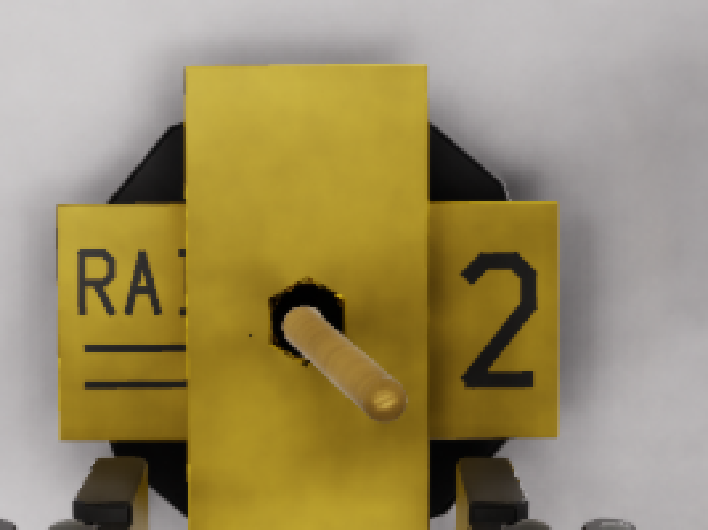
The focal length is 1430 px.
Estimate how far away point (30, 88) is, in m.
0.231
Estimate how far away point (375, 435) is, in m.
0.213
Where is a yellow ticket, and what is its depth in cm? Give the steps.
Position in the image: (322, 194)
Endpoints: (185, 321), (429, 318)
Size in the image = sqrt((429 - 185)^2 + (321 - 318)^2) = 244 px
Actual size: about 3.6 cm
Distance from the camera = focal length * actual size / size in the image = 1430 * 3.6 / 244 = 21.1 cm
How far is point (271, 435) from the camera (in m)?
0.213
